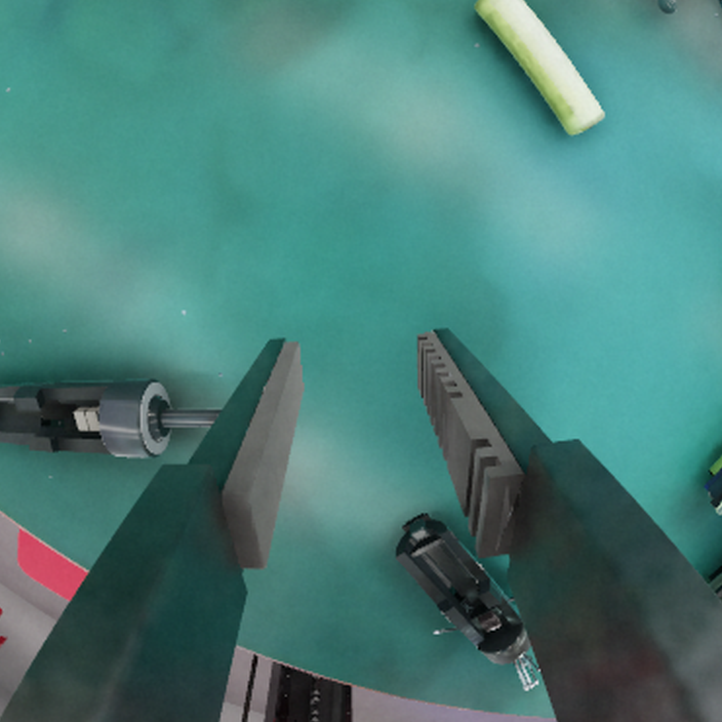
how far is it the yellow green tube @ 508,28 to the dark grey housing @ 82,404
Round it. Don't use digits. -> nineteen centimetres
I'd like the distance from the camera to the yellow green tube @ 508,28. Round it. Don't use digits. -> ten centimetres
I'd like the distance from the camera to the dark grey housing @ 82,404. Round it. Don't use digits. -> thirteen centimetres
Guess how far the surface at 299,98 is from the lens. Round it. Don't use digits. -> twelve centimetres
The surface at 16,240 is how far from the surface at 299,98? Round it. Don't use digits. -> twelve centimetres
